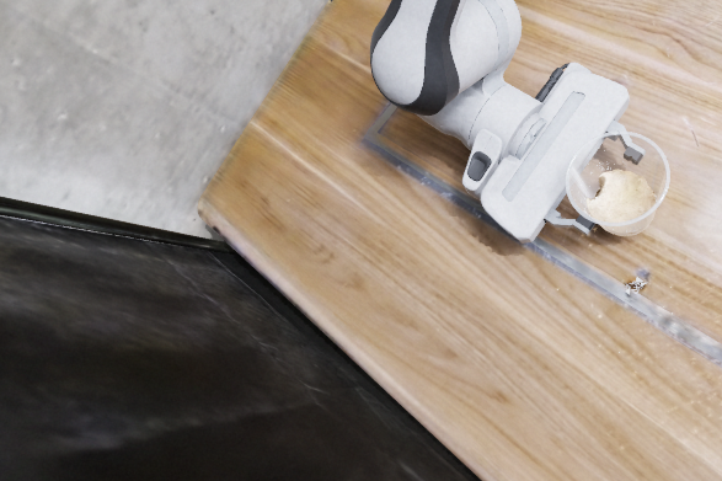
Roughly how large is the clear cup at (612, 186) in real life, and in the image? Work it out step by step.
True span ≈ 9.5 cm
Edges: (592, 222), (643, 135)
Span in the image = √((643 − 592)² + (222 − 135)²) = 101 px
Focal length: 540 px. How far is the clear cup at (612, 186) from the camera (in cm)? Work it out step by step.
Depth = focal length × true span ÷ span in the image = 540 × 9.5 ÷ 101 = 50.8 cm
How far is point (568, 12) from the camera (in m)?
0.712
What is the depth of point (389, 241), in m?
0.742
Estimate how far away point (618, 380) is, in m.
0.588
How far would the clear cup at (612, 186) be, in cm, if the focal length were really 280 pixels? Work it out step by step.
Depth = focal length × true span ÷ span in the image = 280 × 9.5 ÷ 101 = 26.3 cm
